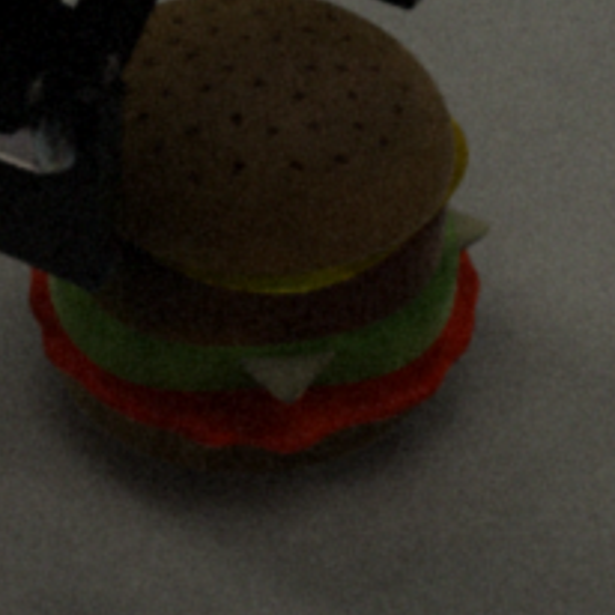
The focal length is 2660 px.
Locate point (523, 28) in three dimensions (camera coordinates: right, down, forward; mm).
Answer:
(45, -58, 549)

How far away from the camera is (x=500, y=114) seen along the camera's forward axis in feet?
1.725

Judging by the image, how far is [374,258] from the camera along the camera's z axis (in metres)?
0.425

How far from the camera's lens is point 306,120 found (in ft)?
1.380

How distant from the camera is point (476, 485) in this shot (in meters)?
0.446

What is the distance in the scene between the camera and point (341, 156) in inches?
16.50

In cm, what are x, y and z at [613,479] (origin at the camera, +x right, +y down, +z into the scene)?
(5.2, 2.9, 44.9)

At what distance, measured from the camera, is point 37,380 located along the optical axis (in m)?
0.462

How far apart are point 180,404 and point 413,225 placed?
49 millimetres

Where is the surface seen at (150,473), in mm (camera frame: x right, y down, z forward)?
(-26, 28, 445)

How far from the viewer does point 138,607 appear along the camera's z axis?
0.422 m

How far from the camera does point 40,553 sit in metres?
0.430

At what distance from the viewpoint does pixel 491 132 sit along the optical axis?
521mm
